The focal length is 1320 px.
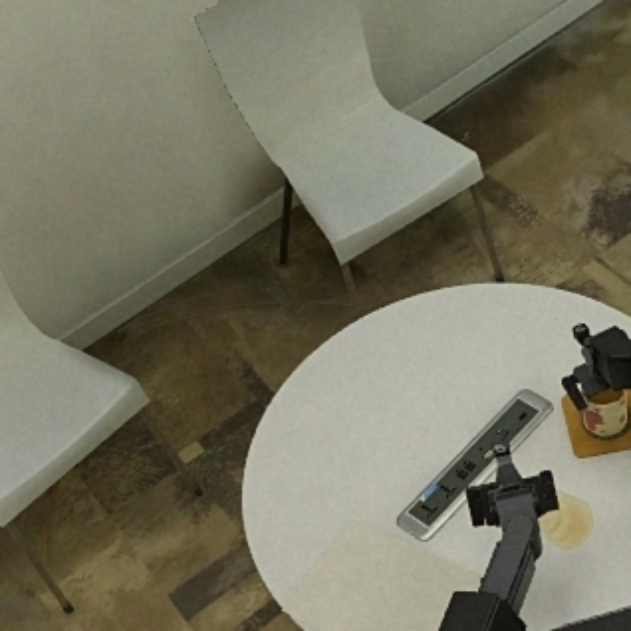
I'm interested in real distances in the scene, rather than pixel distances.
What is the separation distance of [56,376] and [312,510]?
998 millimetres

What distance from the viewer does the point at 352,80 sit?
3.586 meters

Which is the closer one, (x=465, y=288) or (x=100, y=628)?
(x=465, y=288)

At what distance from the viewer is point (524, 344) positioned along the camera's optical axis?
2.592 m

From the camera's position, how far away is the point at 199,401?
11.909ft

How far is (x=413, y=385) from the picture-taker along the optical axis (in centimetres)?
258.3

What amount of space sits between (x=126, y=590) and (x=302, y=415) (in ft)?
3.131

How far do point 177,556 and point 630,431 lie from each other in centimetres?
136.3

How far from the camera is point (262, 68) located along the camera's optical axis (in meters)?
3.463

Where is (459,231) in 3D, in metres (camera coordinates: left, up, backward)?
(-0.418, 0.244, -3.842)

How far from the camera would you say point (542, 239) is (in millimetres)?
3753

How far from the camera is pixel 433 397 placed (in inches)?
100.55

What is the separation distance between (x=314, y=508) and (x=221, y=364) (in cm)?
130.4

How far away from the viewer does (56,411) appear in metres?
3.131

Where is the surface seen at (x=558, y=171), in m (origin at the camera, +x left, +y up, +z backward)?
(-0.721, 0.426, -3.914)

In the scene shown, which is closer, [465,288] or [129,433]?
[465,288]
